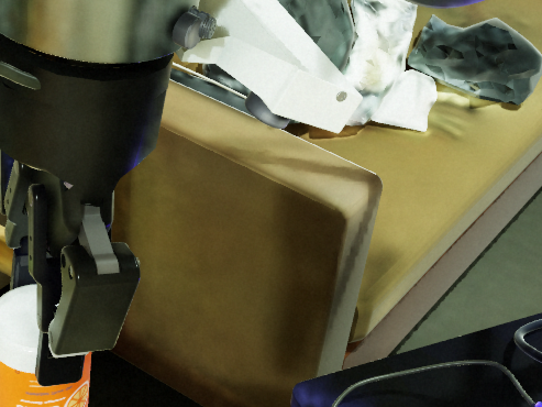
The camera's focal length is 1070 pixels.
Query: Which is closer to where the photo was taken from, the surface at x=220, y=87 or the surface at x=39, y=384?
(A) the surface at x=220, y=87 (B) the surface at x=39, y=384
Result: (B) the surface at x=39, y=384
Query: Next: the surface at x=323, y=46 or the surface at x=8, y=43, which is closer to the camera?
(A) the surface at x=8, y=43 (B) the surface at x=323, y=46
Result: (A) the surface at x=8, y=43
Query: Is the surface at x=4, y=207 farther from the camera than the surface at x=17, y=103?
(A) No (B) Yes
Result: (B) Yes
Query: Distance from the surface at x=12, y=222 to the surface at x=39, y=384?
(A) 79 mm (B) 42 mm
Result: (A) 79 mm
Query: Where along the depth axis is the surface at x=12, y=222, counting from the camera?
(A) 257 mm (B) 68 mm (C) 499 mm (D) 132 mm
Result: (C) 499 mm
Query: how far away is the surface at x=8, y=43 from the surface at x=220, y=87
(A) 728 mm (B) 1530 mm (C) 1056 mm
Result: (B) 1530 mm
